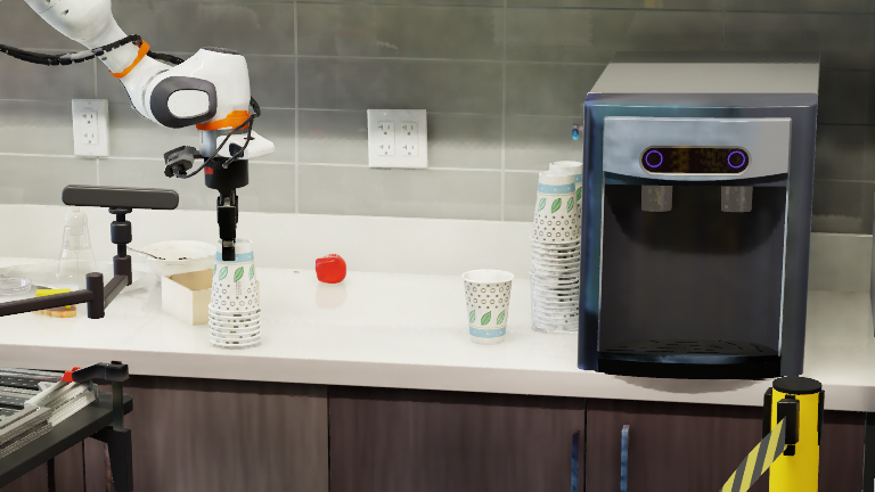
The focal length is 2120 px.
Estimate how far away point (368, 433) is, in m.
3.542
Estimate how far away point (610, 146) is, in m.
3.340
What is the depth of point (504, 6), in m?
3.934
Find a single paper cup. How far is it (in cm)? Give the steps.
Location: (488, 318)
Endpoints: (487, 270), (487, 345)
Size in the image = 345 - 270 = 75 px
Physical size ≈ 13.4 cm
Distance = focal length × physical size / size in the image = 2120 × 13.4 / 75 = 378.8 cm
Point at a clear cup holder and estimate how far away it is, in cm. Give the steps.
Location: (564, 286)
Endpoints: (553, 274), (553, 332)
Size in the image = 332 - 274 = 58 px
Physical size ≈ 10.3 cm
Distance = focal length × physical size / size in the image = 2120 × 10.3 / 58 = 376.5 cm
